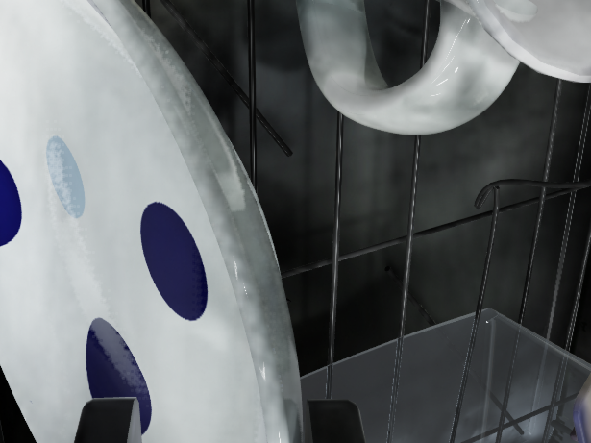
pixel (101, 333) rearward offset from pixel (157, 299) (millimetres) = 31
pixel (574, 408) camera depth (millimetres) = 192
pixel (201, 93) vs pixel (406, 25) nearer camera = pixel (201, 93)
camera range to pixel (500, 184) (millimetres) = 283
pixel (86, 10) distance from viewpoint (millimetres) = 142
pixel (101, 333) → pixel (157, 299) length (millimetres) = 38
